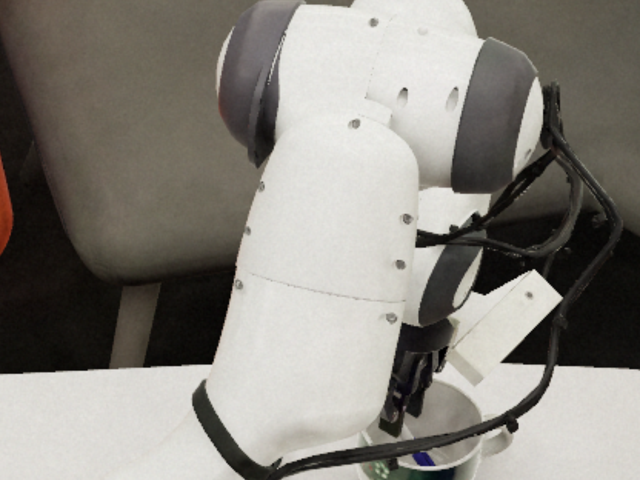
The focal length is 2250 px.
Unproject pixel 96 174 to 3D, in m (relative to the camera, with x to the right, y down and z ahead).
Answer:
(-0.274, -0.080, 2.746)

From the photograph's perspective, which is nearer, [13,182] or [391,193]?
[391,193]

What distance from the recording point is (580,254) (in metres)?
3.380

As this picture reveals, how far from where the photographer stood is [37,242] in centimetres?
330.3

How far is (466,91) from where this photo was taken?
144.3 centimetres

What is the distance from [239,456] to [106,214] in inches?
52.60

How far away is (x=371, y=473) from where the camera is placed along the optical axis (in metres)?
2.105

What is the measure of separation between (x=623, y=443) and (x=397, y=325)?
87.0cm

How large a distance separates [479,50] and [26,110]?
5.046 ft

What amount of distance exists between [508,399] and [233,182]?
23.99 inches

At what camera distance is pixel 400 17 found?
4.887 feet

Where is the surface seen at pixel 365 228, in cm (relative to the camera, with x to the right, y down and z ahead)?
(2.8, -0.7, 138.0)

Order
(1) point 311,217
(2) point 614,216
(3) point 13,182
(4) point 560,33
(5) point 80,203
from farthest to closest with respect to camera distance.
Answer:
(3) point 13,182 > (4) point 560,33 > (5) point 80,203 > (2) point 614,216 > (1) point 311,217

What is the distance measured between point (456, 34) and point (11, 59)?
159.6 cm

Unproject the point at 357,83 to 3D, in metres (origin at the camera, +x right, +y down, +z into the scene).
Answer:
(0.024, -0.100, 1.447)

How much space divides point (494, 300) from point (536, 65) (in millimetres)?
1024

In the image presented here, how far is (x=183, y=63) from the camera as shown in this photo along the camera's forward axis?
291.0cm

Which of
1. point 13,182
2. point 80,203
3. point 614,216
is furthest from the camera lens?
point 13,182

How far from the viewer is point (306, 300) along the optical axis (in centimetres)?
137.8

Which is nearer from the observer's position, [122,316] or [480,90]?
[480,90]

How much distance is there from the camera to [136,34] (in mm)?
2948

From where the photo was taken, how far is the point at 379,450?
143.9 cm
